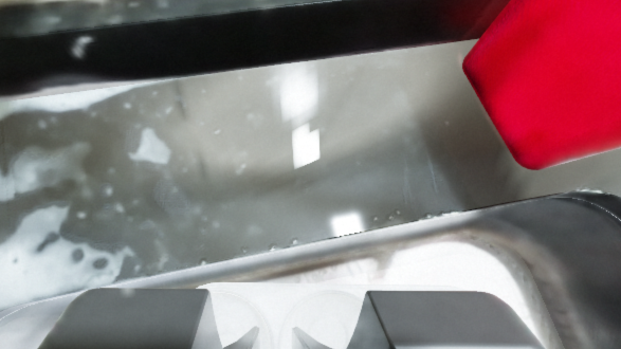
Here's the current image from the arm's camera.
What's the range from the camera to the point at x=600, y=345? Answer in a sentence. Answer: Seen from the camera, the point at x=600, y=345 lies at a depth of 322 mm.
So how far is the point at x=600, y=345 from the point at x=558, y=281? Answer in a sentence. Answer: The Euclidean distance from the point at x=600, y=345 to the point at x=558, y=281 measures 53 mm.
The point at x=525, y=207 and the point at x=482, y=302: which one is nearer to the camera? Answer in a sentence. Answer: Between the point at x=482, y=302 and the point at x=525, y=207, the nearer to the camera turns out to be the point at x=482, y=302.
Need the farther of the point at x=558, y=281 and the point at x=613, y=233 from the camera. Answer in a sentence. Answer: Between the point at x=558, y=281 and the point at x=613, y=233, the greater distance from the camera belongs to the point at x=558, y=281.
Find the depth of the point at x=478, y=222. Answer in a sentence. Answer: Along the camera's viewing axis, the point at x=478, y=222 is 353 mm out.
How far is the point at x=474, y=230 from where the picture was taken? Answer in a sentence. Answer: Along the camera's viewing axis, the point at x=474, y=230 is 357 mm out.
